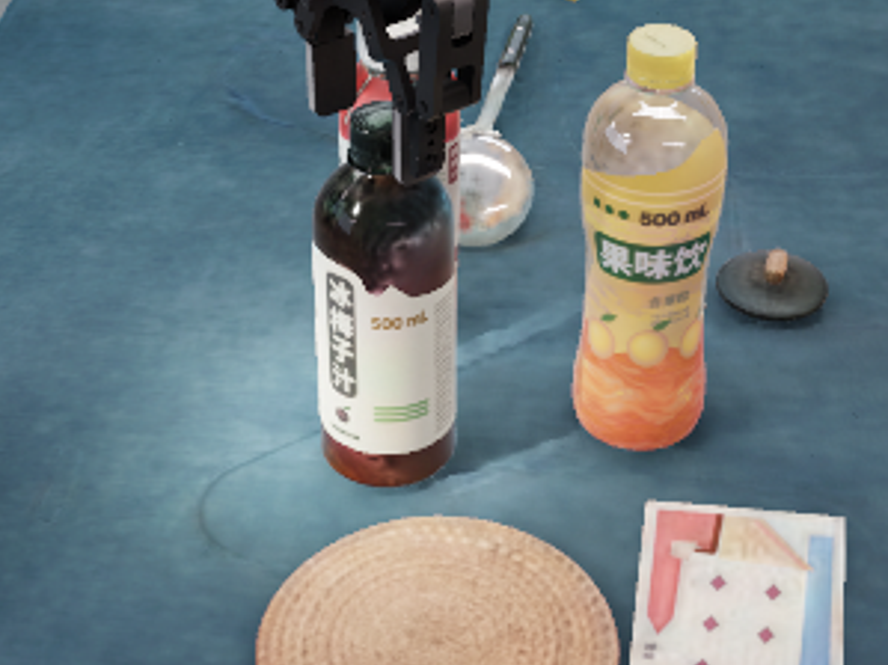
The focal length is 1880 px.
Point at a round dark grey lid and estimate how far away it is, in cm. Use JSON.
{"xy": [767, 277], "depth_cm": 101.4}
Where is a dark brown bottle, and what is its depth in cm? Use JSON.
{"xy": [378, 399], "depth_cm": 87.2}
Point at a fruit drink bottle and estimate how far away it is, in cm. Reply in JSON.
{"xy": [651, 298], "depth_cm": 87.6}
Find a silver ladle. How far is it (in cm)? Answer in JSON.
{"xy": [488, 206], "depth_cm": 106.6}
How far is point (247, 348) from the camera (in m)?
0.995
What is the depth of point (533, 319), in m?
1.018
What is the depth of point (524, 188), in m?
1.075
